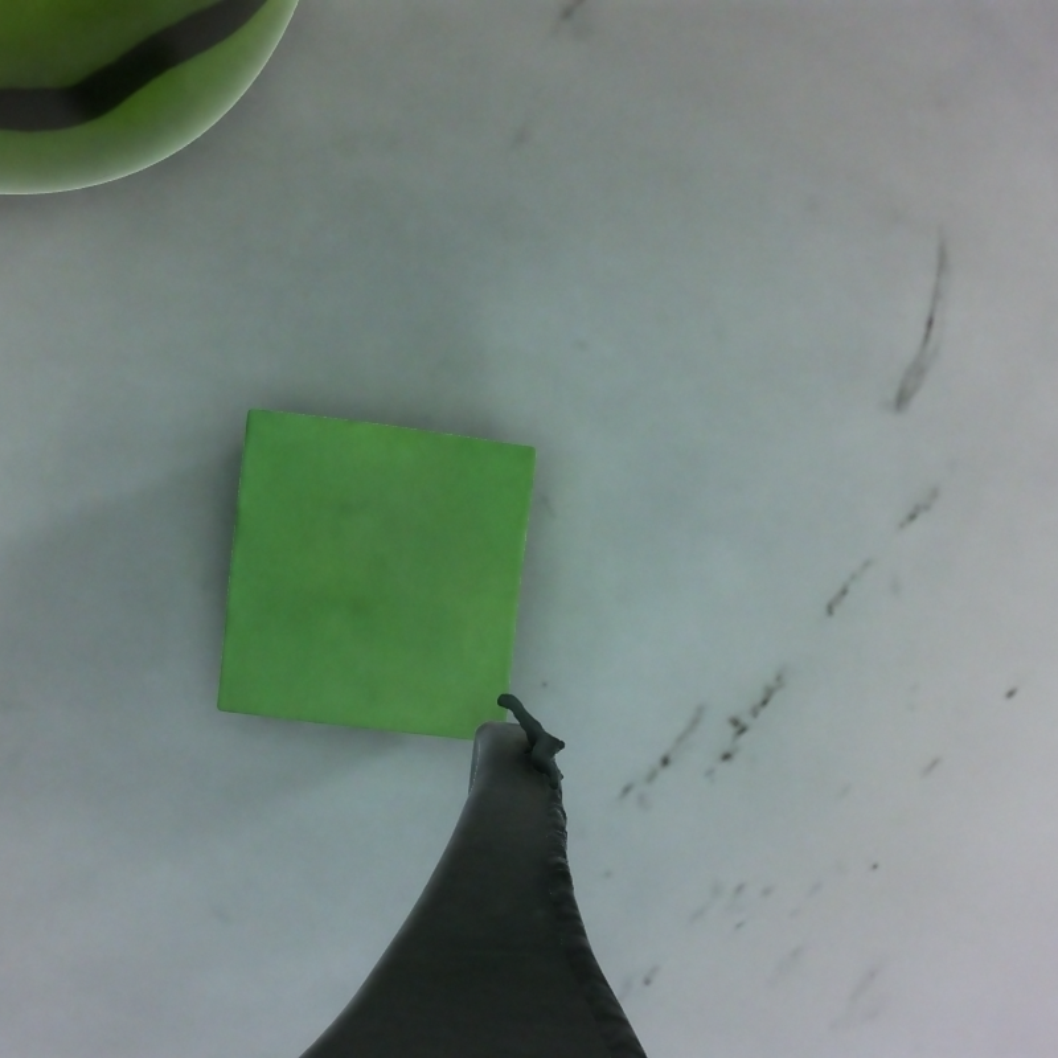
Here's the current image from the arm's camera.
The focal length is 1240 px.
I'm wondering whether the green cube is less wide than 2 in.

yes

